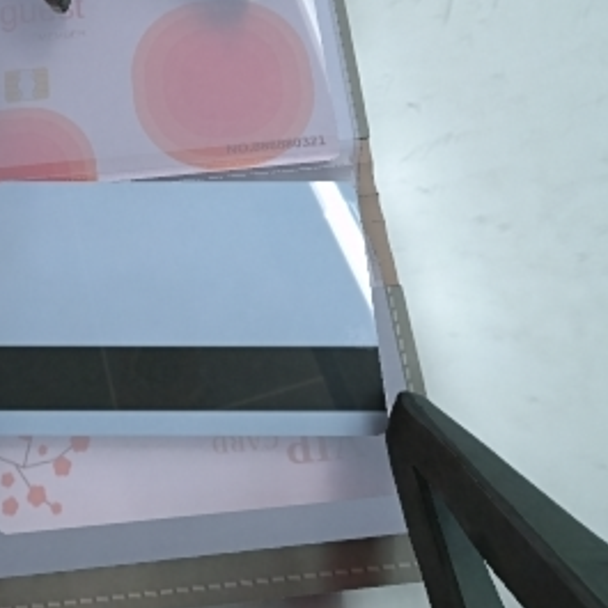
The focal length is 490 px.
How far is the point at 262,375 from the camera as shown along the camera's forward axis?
109 mm

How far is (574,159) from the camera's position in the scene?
0.148 metres

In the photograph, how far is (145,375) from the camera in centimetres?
10.1

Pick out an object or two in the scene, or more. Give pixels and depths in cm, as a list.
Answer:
- light grey card (122, 285): 10.1 cm

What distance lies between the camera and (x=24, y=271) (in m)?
0.095

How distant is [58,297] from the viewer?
3.80 inches
